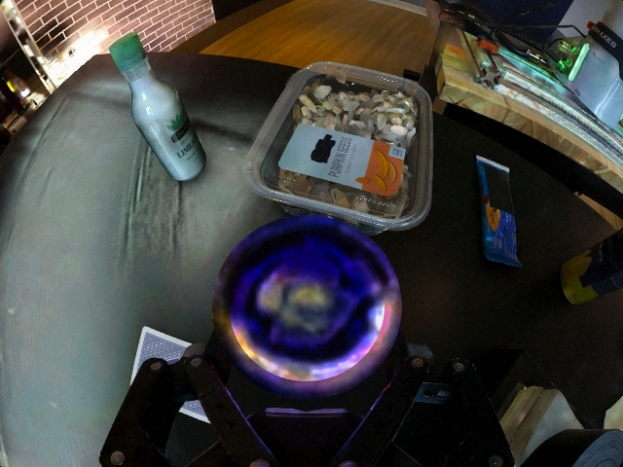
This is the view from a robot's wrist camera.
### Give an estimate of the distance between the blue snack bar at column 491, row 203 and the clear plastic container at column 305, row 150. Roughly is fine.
20 cm

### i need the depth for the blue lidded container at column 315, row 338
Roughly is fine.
11 cm

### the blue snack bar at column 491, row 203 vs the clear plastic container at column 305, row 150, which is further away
The blue snack bar

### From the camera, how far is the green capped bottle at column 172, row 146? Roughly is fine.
22 cm

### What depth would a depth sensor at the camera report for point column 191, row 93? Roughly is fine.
34 cm

